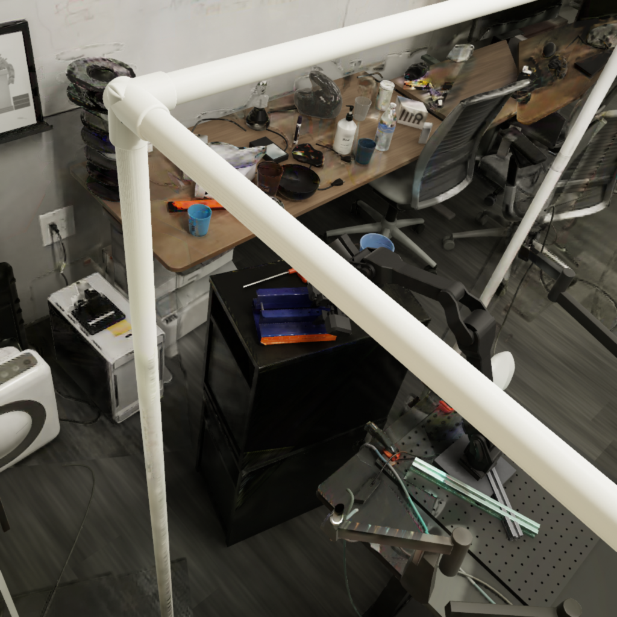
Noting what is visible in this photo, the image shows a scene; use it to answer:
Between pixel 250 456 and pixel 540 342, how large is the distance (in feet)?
5.993

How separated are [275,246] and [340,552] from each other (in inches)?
77.46

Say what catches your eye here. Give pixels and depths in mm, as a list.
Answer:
- pump bottle [340, 146]: 2650 mm
- chair [449, 159]: 2833 mm
- teal cup [363, 151]: 2604 mm

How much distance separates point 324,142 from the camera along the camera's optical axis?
2716 mm

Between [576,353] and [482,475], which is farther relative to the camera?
[576,353]

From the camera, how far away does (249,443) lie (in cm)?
181.9

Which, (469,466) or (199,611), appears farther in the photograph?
(199,611)

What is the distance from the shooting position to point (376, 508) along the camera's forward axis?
147.3 cm

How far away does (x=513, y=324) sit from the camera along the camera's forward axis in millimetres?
3234

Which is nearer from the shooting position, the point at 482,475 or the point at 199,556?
the point at 482,475

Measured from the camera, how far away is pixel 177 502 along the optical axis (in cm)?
234.0

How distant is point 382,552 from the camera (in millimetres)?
1406

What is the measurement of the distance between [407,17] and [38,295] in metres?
2.174

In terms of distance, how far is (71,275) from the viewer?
8.967 ft

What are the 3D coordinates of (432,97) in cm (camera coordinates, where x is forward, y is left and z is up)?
(304.9, -55.8, 95.0)

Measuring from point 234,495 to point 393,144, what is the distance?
1555mm

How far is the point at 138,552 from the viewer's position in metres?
2.203

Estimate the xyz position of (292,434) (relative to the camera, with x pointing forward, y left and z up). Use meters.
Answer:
(1.899, 0.045, -0.355)
